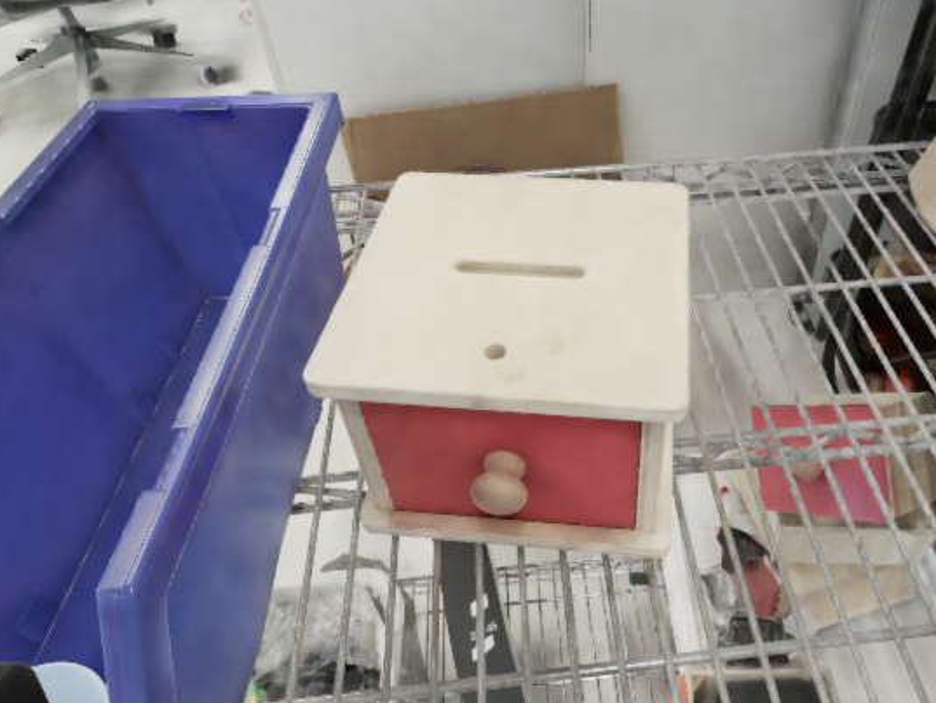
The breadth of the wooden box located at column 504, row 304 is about 15 cm.
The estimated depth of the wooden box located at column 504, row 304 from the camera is 32 cm.
